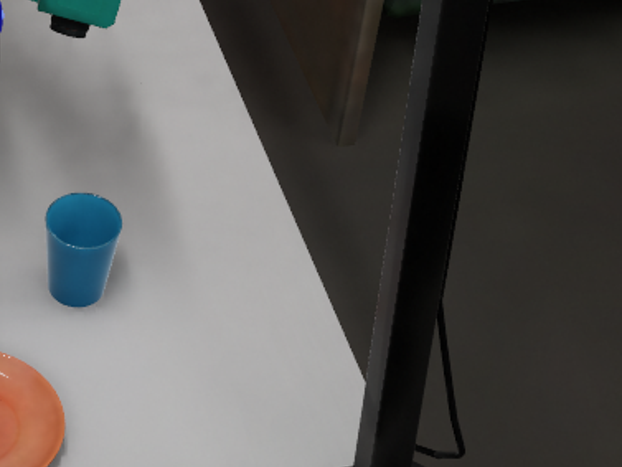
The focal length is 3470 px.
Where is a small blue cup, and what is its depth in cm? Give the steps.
Position in the image: (70, 231)
Opposite edges: (83, 193), (83, 306)
Apparent size = 306 - 193 = 113 px
True size ≈ 6.2 cm
Distance from the camera = focal length · true size / apparent size = 3470 · 6.2 / 113 = 190.4 cm
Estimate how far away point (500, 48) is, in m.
2.993
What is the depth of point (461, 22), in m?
1.533
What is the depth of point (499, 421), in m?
2.689
